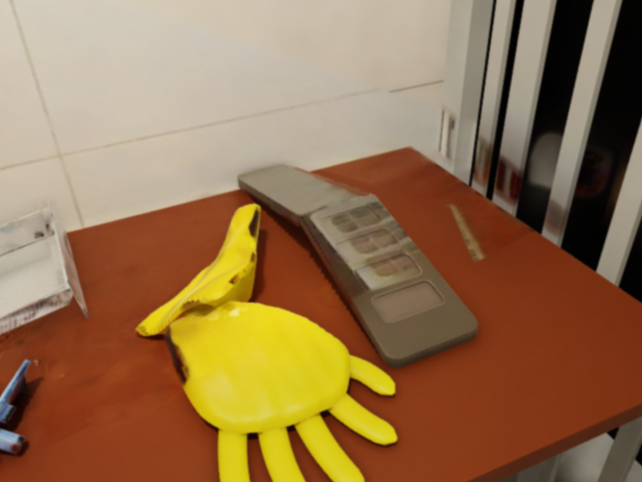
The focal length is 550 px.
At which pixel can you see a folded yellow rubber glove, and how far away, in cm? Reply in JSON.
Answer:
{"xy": [240, 241], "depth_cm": 60.7}

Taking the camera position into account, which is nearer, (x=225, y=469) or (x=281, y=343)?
(x=225, y=469)

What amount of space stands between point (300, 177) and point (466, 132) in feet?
1.05

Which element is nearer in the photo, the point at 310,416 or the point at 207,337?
the point at 310,416

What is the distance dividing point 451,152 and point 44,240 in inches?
25.10

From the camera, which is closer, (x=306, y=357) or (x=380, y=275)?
(x=306, y=357)

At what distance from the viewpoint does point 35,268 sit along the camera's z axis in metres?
0.63

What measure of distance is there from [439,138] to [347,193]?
0.35 m

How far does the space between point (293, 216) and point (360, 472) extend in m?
0.30

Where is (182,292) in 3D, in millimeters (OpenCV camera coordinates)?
(-154, 56, 607)

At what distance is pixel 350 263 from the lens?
585 millimetres

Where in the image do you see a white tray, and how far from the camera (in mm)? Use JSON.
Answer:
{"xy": [32, 258], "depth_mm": 636}

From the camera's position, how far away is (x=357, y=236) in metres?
0.61

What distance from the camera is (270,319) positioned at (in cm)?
52.6

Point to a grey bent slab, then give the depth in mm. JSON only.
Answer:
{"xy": [341, 220], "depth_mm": 627}

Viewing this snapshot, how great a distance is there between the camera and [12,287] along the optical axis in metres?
0.61

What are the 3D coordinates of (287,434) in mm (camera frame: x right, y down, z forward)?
(-28, 159, 465)

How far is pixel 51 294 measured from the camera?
557mm

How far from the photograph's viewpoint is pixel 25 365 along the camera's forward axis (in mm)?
489

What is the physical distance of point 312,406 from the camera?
18.51 inches
